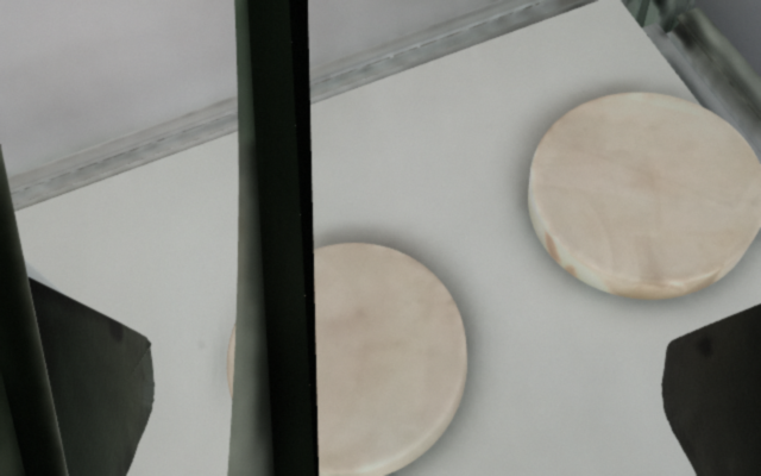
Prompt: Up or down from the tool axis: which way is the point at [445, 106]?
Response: Down

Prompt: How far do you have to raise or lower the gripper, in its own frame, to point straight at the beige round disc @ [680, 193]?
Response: 3.6 cm down

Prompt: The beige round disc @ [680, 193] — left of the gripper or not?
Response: No

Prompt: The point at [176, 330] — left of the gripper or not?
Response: Yes

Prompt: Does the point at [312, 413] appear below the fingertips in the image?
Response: Yes

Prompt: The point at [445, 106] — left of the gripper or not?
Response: No

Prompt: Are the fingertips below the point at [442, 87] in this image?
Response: Yes

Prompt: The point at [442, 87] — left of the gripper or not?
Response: No

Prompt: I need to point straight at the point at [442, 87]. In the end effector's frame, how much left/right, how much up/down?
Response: 2.3 cm right and 1.4 cm down

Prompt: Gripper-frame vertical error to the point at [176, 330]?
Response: 9.1 cm down

